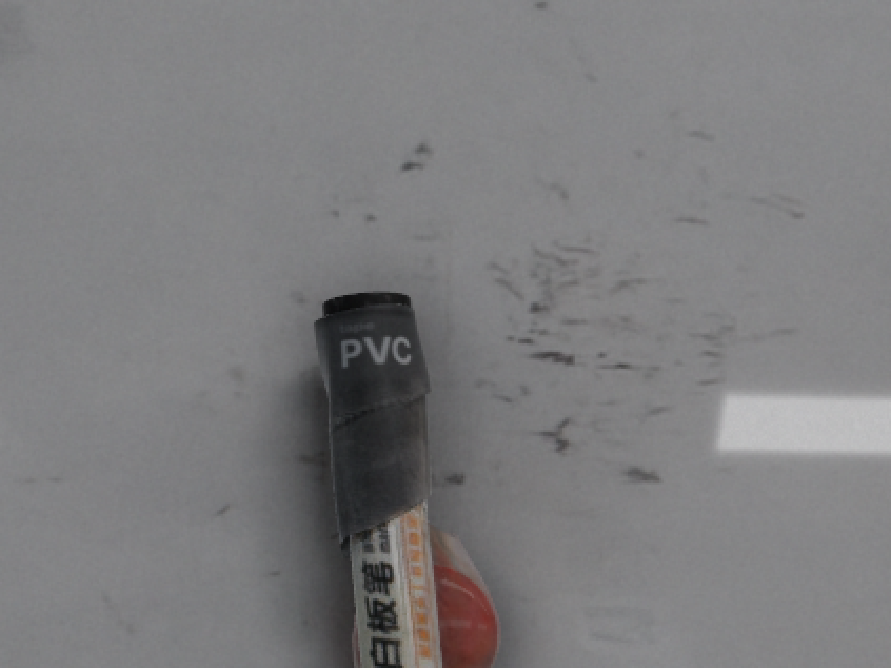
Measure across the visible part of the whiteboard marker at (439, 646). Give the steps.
True size ≈ 2.9 cm
Endpoints: (354, 657), (501, 639)
Size in pixels = √((501 - 354)² + (657 - 639)²) = 148 px
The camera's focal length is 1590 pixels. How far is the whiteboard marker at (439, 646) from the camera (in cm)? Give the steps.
Distance = focal length · true size / size in pixels = 1590 · 2.9 / 148 = 31.2 cm
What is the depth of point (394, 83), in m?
0.330
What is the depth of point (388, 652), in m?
0.298
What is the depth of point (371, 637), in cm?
30.0
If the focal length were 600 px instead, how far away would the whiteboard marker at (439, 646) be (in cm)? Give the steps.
Distance = focal length · true size / size in pixels = 600 · 2.9 / 148 = 11.8 cm
